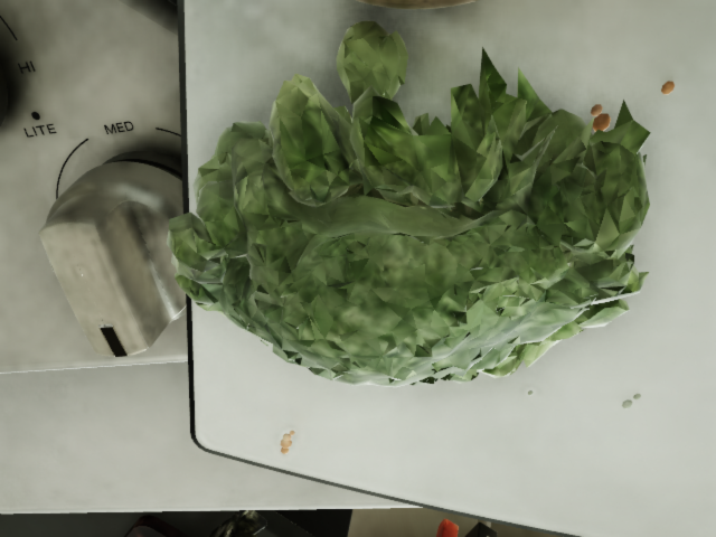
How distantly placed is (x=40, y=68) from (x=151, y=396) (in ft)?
0.37

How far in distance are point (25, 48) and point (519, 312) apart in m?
0.14

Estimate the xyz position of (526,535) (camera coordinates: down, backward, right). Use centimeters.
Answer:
(56.5, -150.0, 35.7)

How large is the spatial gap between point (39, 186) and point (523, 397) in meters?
0.14

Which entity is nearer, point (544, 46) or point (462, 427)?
point (544, 46)

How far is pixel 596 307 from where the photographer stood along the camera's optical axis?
0.355 feet

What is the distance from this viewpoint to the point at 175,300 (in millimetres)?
180

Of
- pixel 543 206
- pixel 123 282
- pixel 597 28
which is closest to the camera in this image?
pixel 543 206

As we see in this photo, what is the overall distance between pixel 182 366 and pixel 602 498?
0.14 m

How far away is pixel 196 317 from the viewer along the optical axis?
156mm

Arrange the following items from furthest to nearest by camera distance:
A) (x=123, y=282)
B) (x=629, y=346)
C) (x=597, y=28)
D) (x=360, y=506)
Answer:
(x=360, y=506), (x=123, y=282), (x=629, y=346), (x=597, y=28)

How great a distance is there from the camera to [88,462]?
260 millimetres

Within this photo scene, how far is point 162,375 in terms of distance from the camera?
236 mm

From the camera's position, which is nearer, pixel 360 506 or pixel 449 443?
pixel 449 443

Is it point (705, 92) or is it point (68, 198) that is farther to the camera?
point (68, 198)

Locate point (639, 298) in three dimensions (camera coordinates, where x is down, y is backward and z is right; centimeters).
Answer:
(0.6, -13.8, 5.5)

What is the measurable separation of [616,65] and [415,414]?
0.274 ft

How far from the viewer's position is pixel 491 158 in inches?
3.55

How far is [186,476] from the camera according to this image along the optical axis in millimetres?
256

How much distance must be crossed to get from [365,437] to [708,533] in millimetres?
81

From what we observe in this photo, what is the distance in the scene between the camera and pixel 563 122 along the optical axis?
0.11 metres

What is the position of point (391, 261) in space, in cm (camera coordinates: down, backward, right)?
(-0.1, -9.1, 0.4)

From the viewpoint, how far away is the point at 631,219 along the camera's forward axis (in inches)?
3.76
